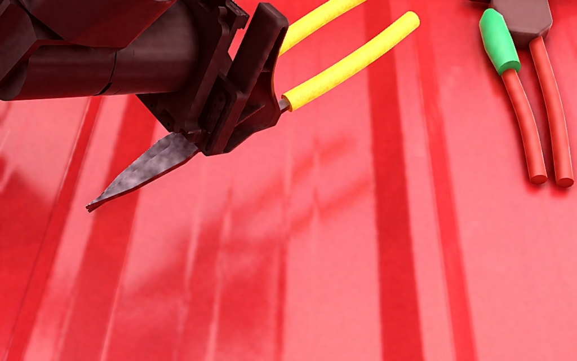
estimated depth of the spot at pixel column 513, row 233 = 20.2 in
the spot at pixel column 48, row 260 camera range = 18.2 in
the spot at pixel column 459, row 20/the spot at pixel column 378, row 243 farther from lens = The spot at pixel column 459, row 20
